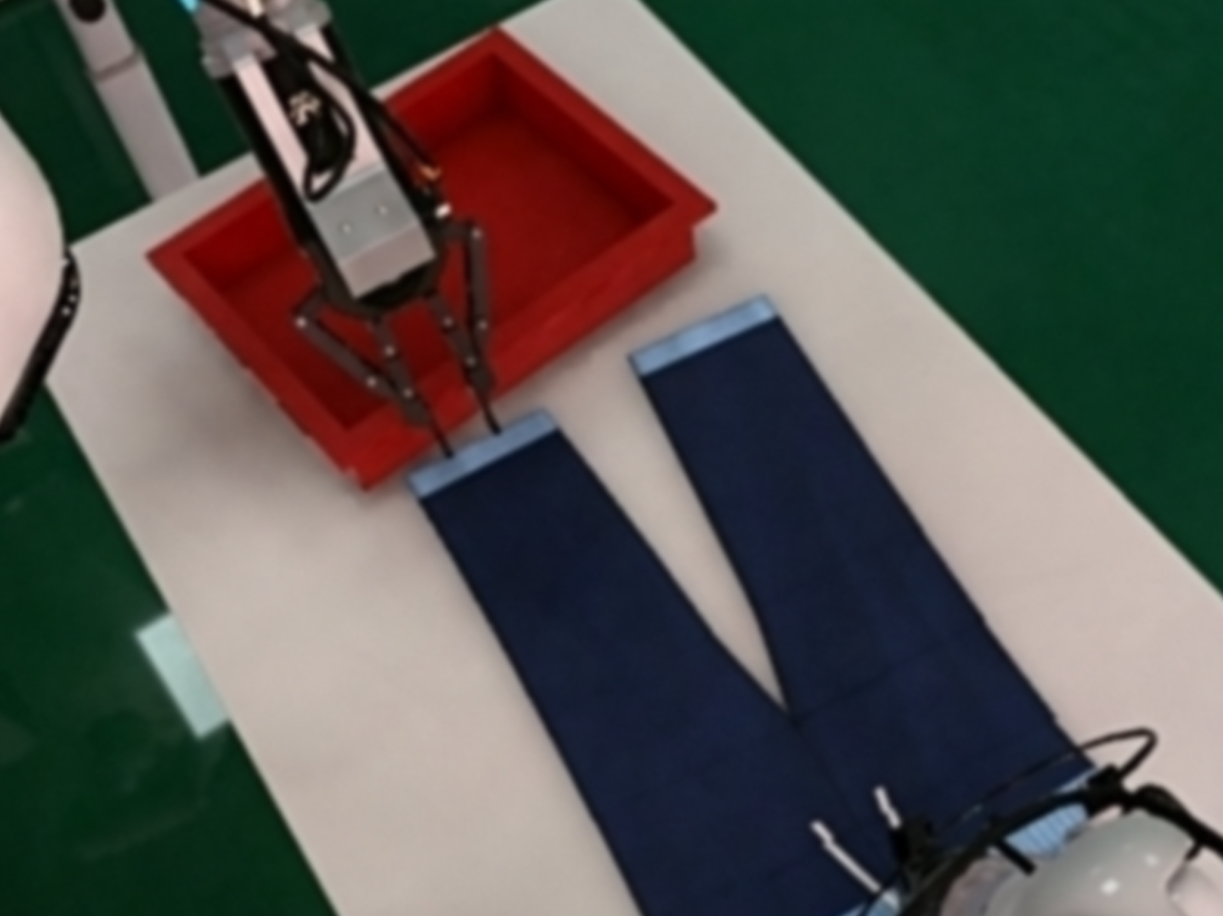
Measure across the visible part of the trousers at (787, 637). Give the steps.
Real span: about 29.3 cm
Edge pixels: (562, 760), (940, 554)
Apparent span = sqrt((940 - 562)^2 + (760 - 554)^2) = 430 px
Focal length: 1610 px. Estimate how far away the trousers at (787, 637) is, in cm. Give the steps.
Depth = focal length * real span / apparent span = 1610 * 29.3 / 430 = 109.7 cm
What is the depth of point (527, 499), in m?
1.162
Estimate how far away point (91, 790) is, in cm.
194.7
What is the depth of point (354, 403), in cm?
122.5
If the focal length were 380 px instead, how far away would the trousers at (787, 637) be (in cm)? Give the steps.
Depth = focal length * real span / apparent span = 380 * 29.3 / 430 = 25.9 cm
